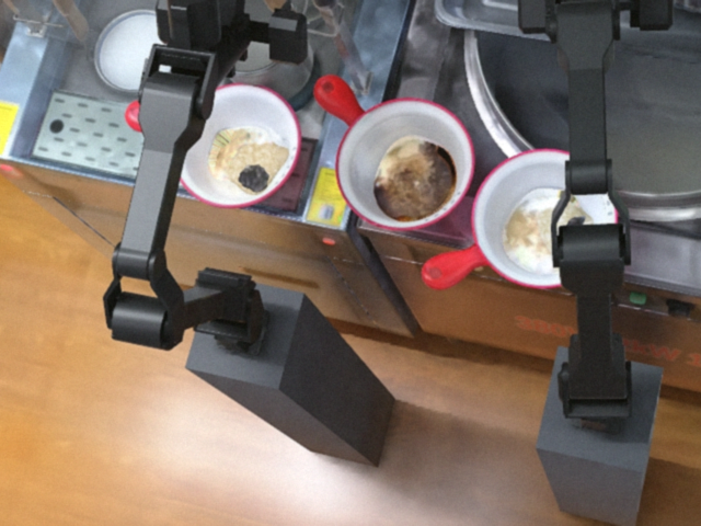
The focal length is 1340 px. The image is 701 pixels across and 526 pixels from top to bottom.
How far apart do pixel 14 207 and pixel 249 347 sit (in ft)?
4.102

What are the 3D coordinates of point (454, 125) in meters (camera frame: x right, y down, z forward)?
(0.139, -0.185, 1.807)

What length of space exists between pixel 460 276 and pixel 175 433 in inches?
44.95

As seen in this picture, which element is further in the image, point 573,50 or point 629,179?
point 629,179

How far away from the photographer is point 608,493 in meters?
2.057

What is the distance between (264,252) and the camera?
217.2 centimetres

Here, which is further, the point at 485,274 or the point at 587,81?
the point at 485,274

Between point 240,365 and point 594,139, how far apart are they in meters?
0.671

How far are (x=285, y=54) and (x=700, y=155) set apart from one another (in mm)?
754

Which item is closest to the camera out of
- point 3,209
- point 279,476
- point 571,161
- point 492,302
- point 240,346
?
point 571,161

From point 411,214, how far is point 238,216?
0.927 feet

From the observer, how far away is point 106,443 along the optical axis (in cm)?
274.2

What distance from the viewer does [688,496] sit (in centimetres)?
249.9

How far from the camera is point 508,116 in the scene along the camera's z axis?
211.2 centimetres

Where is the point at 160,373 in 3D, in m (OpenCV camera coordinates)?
(-0.391, 0.226, 2.763)

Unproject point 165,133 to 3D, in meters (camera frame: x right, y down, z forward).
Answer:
(-0.202, -0.142, 1.470)

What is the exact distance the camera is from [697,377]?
229.3cm

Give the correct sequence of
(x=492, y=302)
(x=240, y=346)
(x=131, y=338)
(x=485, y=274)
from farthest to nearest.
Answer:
1. (x=492, y=302)
2. (x=485, y=274)
3. (x=240, y=346)
4. (x=131, y=338)

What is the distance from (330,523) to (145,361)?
0.517 metres

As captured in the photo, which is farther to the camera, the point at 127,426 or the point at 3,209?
the point at 3,209

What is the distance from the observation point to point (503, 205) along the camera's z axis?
5.956 feet

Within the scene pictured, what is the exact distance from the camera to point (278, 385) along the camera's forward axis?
1851 mm

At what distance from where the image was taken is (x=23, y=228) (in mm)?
2914
